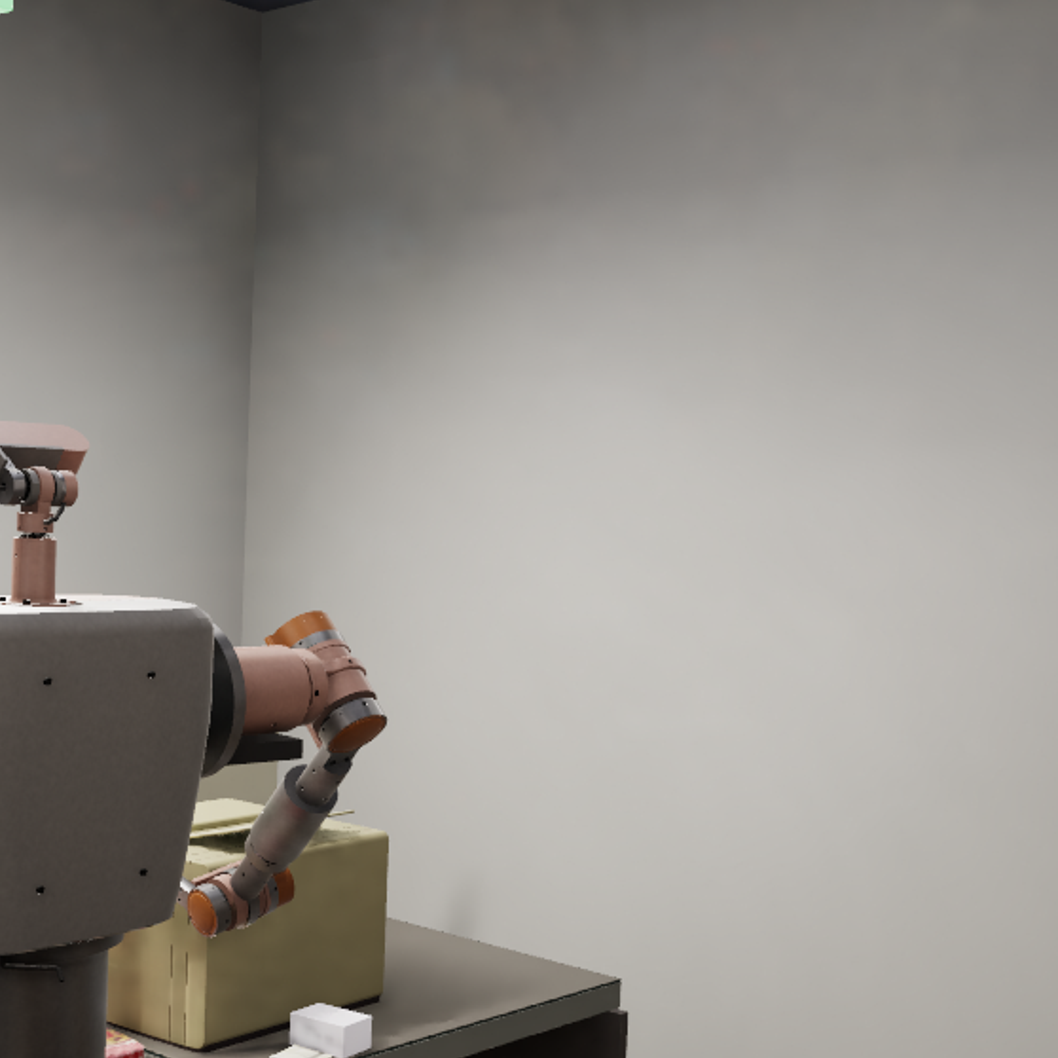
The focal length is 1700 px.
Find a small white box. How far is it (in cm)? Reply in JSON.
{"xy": [346, 1026], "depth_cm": 222.8}
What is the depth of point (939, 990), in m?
3.096
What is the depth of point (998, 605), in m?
3.010
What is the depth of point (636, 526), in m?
3.539
